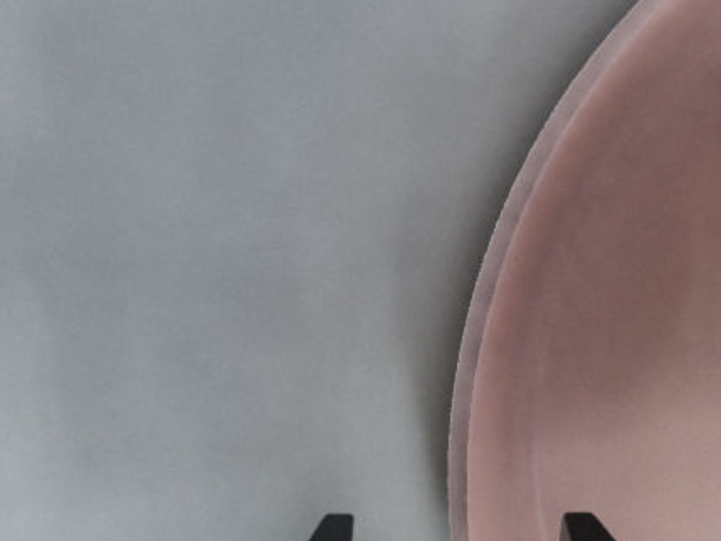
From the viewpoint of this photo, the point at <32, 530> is 16.5cm away.
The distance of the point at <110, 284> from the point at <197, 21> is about 4.5cm.
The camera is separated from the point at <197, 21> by 16.3cm.
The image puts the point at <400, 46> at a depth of 16.8cm.
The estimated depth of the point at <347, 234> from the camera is 16.9cm.
